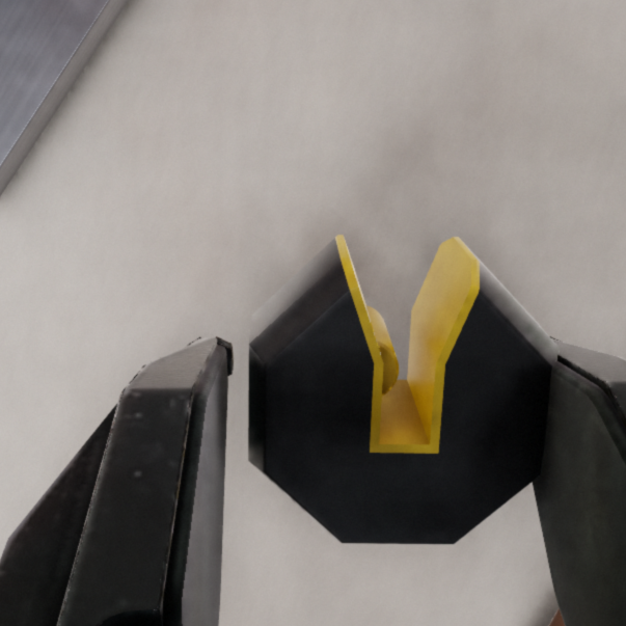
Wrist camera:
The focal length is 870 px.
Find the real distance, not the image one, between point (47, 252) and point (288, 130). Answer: 4.5 centimeters
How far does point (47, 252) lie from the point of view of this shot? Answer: 14.6 centimeters
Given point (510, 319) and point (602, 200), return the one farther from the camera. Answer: point (602, 200)
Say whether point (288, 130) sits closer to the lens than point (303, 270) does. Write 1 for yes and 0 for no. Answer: 0
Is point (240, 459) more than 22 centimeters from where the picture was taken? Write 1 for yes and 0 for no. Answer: 0
